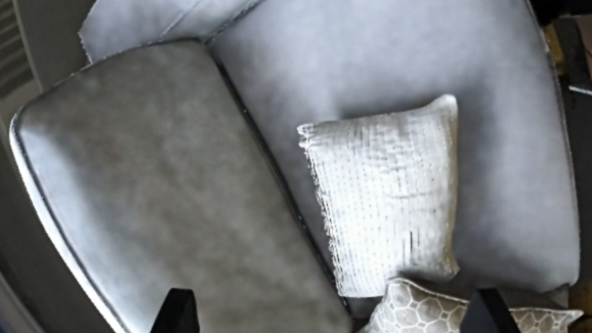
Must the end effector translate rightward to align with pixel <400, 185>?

Yes

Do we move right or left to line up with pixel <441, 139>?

Right, as far as I can tell.

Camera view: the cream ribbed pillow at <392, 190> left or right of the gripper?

My answer: right.

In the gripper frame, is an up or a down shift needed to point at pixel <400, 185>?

In the gripper's own frame, the vertical direction toward pixel <400, 185> is down.

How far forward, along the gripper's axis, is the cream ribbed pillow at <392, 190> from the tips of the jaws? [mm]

It's 341 millimetres.

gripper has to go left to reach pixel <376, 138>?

No

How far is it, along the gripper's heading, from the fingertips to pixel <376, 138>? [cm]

Roughly 37.8 centimetres.

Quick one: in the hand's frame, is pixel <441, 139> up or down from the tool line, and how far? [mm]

For the arm to point straight at pixel <441, 139>, its up/down shift in the gripper's own frame is 64 millimetres down.

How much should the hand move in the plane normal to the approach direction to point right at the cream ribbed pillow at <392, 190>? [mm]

Go 98 millimetres right and 145 millimetres down.

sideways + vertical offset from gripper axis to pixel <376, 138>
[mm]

It's 74 millimetres right and 76 millimetres down in the gripper's frame.

